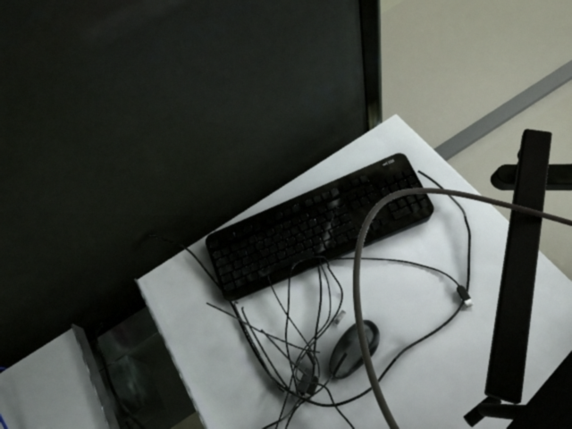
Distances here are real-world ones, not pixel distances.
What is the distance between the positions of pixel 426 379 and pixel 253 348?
312mm

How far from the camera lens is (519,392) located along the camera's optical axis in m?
0.316

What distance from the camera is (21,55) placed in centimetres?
60.9

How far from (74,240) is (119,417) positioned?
1.197ft

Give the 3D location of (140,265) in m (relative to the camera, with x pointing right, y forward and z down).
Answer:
(-0.336, 1.092, 0.119)

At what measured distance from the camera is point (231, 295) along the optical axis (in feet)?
3.054

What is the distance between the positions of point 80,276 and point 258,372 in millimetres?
438

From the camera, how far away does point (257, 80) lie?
2.839 feet

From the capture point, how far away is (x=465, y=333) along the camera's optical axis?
0.832 m

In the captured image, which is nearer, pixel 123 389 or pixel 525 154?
pixel 525 154

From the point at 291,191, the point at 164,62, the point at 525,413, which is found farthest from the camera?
the point at 291,191

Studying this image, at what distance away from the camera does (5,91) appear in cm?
63.2

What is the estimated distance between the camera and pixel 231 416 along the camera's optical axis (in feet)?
2.757

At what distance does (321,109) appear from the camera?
102.9 cm

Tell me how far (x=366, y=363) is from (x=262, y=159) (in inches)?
32.35

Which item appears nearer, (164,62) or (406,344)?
(164,62)

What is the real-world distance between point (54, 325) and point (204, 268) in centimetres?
40.5

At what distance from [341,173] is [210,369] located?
0.484m

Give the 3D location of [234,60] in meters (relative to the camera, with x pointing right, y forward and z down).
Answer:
(-0.087, 0.802, -0.262)

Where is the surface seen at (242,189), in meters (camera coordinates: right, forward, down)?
(-0.100, 1.090, -0.057)

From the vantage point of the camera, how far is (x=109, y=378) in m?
0.983

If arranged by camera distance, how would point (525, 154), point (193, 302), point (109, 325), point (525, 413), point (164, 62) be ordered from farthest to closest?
point (109, 325) → point (193, 302) → point (164, 62) → point (525, 154) → point (525, 413)
